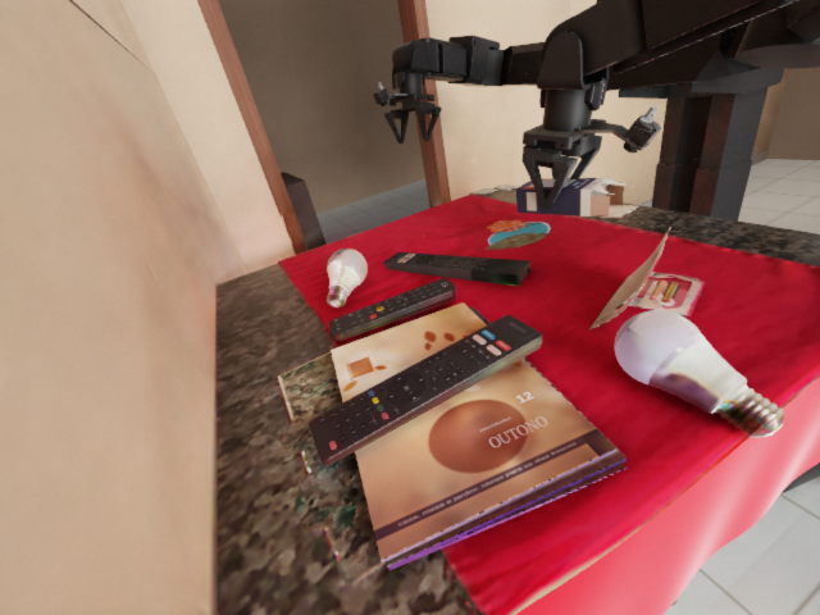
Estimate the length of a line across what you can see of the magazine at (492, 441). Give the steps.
True size: about 16.4 cm
Opposite edges: (366, 502), (571, 404)
Size in the image = sqrt((571 - 366)^2 + (502 - 404)^2) = 227 px
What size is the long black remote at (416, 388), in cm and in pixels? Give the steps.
True size: about 21.0 cm
Opposite edges: (315, 445), (529, 326)
Size in the image = sqrt((529 - 315)^2 + (445 - 326)^2) = 245 px
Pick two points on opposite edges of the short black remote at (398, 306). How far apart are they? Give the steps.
True size: about 16.4 cm
Opposite edges: (330, 332), (455, 286)
Size in the image = sqrt((455 - 330)^2 + (332 - 286)^2) = 133 px
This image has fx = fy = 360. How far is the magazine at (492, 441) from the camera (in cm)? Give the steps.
Depth = focal length * true size / size in the image = 360 * 16.4 / 227 = 26.0 cm
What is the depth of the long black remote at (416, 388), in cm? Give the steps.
Depth = focal length * true size / size in the image = 360 * 21.0 / 245 = 30.9 cm
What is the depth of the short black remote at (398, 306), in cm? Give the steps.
Depth = focal length * true size / size in the image = 360 * 16.4 / 133 = 44.4 cm
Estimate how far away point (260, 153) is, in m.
1.333
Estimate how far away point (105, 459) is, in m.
0.178
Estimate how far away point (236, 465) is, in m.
0.308
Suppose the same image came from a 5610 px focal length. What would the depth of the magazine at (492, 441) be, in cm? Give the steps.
Depth = focal length * true size / size in the image = 5610 * 16.4 / 227 = 405.3 cm
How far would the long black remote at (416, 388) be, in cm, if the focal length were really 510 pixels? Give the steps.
Depth = focal length * true size / size in the image = 510 * 21.0 / 245 = 43.7 cm
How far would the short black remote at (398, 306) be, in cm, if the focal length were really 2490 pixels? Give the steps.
Depth = focal length * true size / size in the image = 2490 * 16.4 / 133 = 307.0 cm
